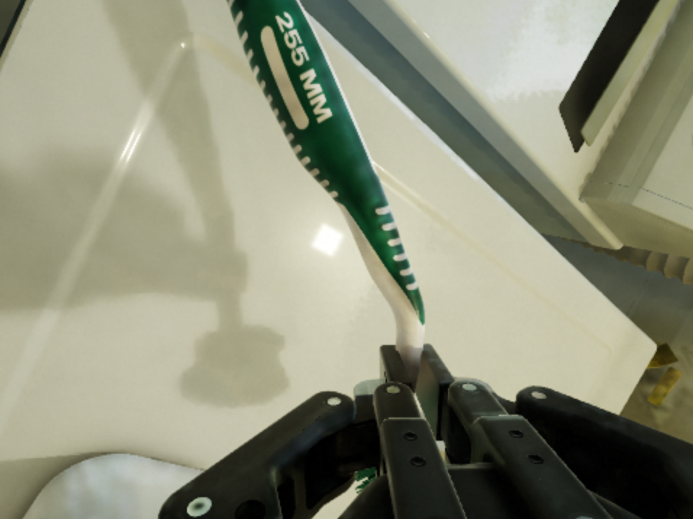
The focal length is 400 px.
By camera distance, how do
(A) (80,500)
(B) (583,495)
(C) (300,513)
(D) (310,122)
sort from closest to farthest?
(B) (583,495), (C) (300,513), (D) (310,122), (A) (80,500)

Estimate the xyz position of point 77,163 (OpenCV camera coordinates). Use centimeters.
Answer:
(-10.8, -3.8, 16.3)

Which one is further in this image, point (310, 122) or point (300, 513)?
point (310, 122)

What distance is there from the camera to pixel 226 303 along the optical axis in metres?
0.210

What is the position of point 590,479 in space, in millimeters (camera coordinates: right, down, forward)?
(68, 62, 110)

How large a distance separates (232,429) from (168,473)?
1.58 inches

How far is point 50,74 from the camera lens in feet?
0.503

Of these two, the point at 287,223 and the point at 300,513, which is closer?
the point at 300,513

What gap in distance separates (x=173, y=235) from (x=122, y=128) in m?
0.048

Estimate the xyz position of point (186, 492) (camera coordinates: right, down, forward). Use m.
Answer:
(-0.033, 0.048, 0.078)

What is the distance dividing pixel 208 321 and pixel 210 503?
141 millimetres

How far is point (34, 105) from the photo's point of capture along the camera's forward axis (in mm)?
153

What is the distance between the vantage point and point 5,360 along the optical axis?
164mm

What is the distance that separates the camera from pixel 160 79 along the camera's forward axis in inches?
6.78

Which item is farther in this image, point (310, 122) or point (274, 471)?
point (310, 122)

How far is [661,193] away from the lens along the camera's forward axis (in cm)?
44.3

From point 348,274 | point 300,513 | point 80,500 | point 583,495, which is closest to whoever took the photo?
point 583,495

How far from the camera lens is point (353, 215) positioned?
0.140m

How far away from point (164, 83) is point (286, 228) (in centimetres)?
8.4

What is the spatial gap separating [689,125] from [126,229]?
1.790 ft

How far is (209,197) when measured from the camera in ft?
0.635

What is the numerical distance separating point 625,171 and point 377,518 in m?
0.513

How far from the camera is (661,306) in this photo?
2.536 feet
